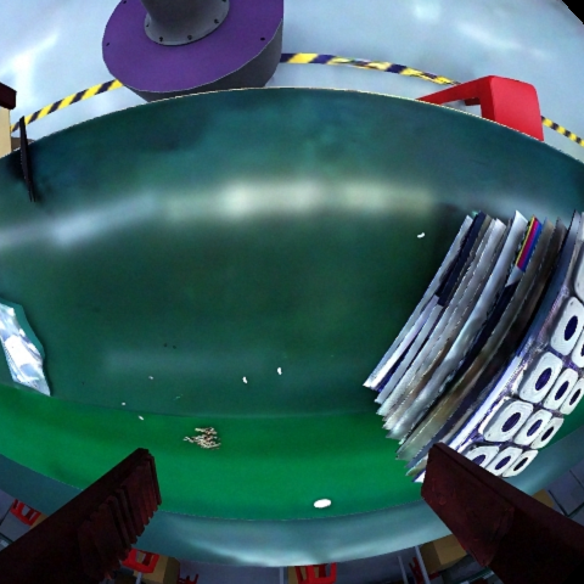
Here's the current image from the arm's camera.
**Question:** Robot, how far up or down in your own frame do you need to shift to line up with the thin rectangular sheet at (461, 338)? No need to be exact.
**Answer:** Up by 4cm.

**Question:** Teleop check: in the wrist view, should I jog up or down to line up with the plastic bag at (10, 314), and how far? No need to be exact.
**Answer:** Up by 5cm.

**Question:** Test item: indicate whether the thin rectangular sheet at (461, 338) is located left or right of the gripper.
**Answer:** Right.

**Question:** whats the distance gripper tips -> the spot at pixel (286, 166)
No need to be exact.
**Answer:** 23cm.

